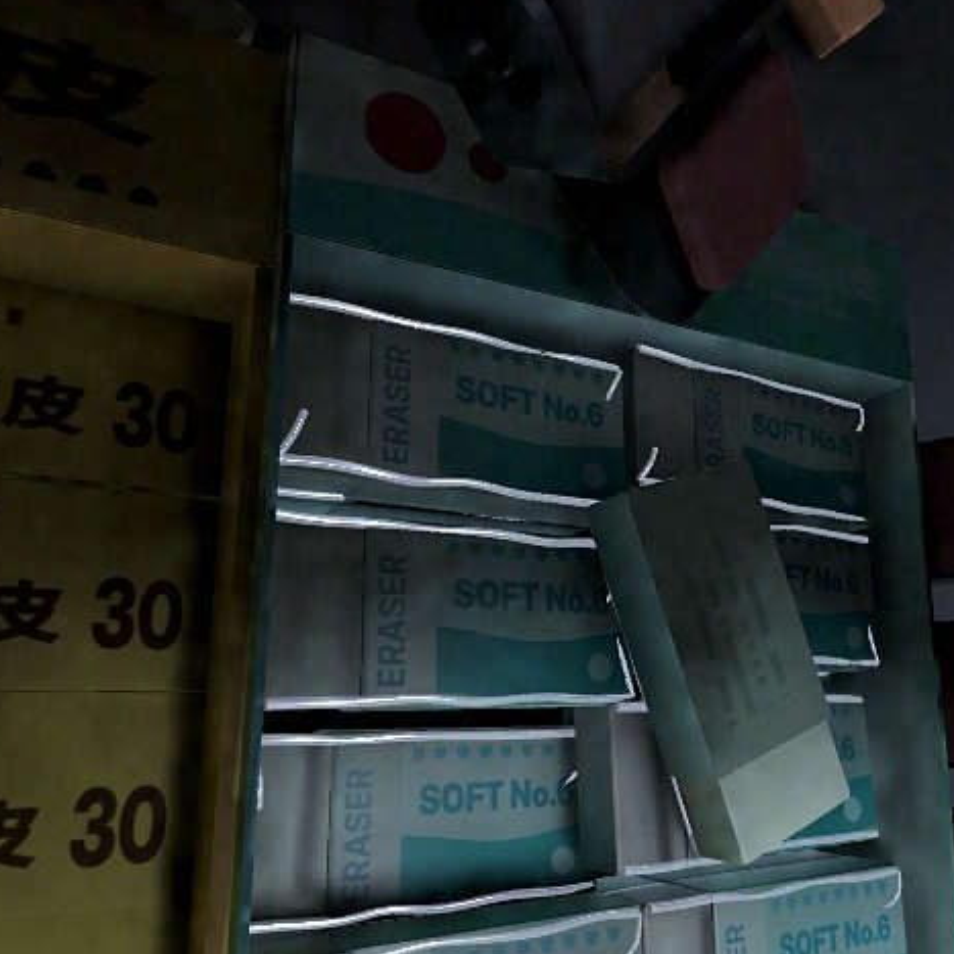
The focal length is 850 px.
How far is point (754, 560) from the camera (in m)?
0.124
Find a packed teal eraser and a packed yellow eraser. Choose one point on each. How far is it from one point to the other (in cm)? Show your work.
Packed teal eraser: at (391, 624), depth ≈ 10.6 cm
Packed yellow eraser: at (76, 779), depth ≈ 9.6 cm
Offset in the image plane ≈ 3.8 cm
Depth offset = 10.6 - 9.6 = 1.0 cm
Straight-line distance = √(offset in the image plane² + depth offset²) = √(3.8² + 1.0²) = 3.9 cm
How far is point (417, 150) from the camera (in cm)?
11.3
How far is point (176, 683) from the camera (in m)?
0.103
